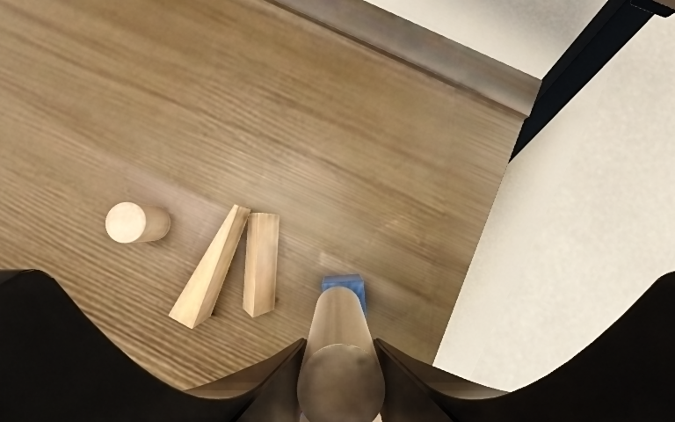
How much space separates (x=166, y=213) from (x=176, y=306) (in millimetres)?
76

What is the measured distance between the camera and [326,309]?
0.134 m

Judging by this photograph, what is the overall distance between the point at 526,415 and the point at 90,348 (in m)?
0.039

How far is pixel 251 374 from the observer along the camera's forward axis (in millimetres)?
63

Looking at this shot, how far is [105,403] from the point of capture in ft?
0.067

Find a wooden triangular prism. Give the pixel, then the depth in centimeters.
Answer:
(256, 258), 20.0 centimeters

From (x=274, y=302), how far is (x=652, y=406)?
22.2cm

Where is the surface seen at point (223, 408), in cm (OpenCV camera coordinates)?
(-1.6, 2.9, 4.0)

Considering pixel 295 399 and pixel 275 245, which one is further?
pixel 275 245

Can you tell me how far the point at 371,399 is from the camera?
89 mm

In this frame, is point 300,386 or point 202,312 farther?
point 202,312

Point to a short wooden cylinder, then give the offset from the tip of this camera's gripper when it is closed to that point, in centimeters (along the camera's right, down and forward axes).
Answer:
[139,223], offset (-14.0, -4.9, 7.6)

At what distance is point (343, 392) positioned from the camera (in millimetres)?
90

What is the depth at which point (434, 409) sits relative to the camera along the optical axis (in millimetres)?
49

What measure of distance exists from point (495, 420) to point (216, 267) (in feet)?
0.639

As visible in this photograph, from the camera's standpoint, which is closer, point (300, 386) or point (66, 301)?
point (66, 301)

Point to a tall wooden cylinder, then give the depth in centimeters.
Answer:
[330, 364], 9.0 centimeters

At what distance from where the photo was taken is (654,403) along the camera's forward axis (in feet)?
0.055

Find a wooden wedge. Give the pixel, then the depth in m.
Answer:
[201, 301], 0.192 m

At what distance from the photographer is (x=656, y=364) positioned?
1.7 centimetres

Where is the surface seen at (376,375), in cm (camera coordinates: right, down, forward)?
(1.3, 5.4, 9.0)
